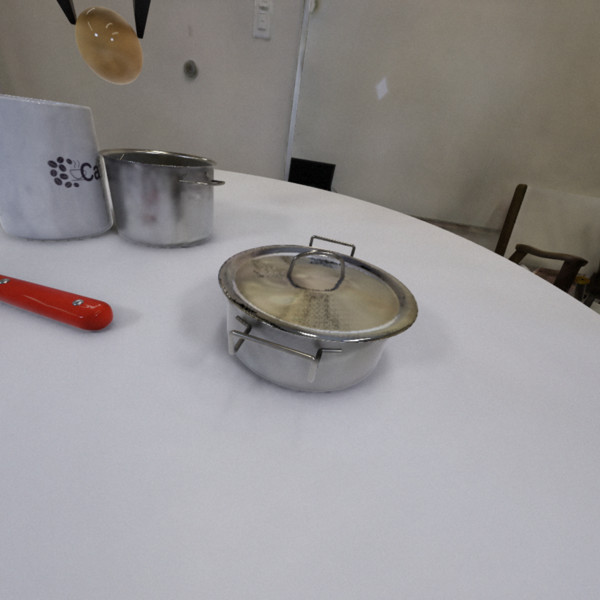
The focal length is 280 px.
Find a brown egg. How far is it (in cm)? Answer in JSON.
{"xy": [103, 26], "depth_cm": 19.4}
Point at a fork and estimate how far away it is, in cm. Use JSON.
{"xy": [64, 305], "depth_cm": 14.3}
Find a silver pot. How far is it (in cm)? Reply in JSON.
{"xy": [169, 213], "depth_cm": 23.0}
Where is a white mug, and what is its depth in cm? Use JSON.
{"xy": [10, 140], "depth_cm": 18.8}
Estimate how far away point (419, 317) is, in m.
0.202
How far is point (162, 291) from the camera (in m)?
0.187
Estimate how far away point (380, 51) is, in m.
1.027
